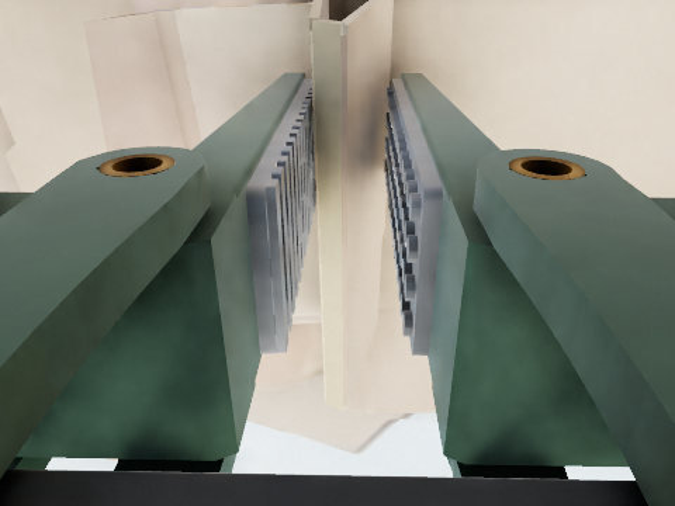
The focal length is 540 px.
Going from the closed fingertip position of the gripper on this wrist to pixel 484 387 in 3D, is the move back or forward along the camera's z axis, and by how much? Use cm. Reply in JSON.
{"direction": "back", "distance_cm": 7.0}

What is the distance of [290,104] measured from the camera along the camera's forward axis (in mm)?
91

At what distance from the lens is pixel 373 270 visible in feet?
0.46

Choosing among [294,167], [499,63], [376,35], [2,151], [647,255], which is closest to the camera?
[647,255]

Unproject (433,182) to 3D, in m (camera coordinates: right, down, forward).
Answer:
(0.010, -0.008, 0.057)

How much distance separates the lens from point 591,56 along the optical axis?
4.77 inches

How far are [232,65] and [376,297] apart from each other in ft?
0.23

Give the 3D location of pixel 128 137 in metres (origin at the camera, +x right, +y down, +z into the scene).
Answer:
(-0.051, -0.028, 0.132)

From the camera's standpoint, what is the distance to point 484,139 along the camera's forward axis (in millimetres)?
68

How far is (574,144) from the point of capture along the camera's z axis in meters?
0.13

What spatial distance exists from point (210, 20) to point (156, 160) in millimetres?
85

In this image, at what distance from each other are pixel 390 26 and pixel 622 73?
0.06 meters

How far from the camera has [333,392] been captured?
13.7 centimetres

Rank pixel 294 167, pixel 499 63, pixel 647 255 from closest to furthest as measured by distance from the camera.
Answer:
pixel 647 255 < pixel 294 167 < pixel 499 63

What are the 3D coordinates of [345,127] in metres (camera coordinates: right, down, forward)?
(0.001, -0.021, 0.092)

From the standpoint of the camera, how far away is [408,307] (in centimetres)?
6.8

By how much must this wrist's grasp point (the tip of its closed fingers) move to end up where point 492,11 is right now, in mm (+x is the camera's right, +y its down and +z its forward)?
(30, -26, -1)

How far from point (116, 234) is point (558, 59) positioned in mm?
117

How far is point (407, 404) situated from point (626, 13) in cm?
12.5

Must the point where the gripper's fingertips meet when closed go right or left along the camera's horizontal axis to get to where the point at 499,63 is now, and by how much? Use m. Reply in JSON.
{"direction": "right", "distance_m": 0.034}

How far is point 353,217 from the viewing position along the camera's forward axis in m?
0.11

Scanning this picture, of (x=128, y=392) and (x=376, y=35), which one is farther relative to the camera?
(x=376, y=35)

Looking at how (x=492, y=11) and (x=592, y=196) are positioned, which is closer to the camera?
(x=592, y=196)

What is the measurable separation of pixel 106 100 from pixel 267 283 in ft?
0.29

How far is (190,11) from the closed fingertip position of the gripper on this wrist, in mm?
44

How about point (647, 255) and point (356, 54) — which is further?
point (356, 54)

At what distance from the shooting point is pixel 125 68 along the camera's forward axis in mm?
123
